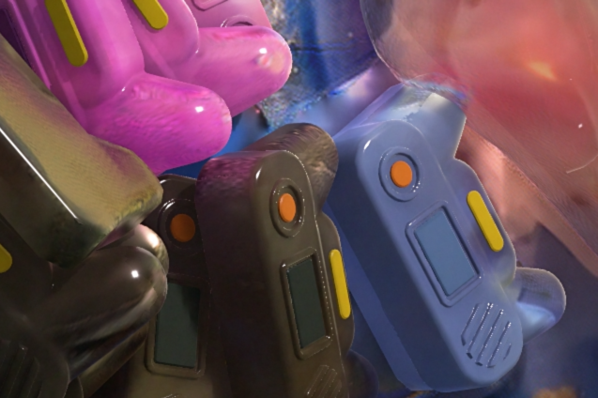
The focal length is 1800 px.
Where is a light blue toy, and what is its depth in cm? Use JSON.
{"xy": [406, 176], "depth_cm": 67.6}
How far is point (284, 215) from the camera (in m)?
0.627
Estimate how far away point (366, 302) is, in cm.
70.3
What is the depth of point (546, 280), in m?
0.719
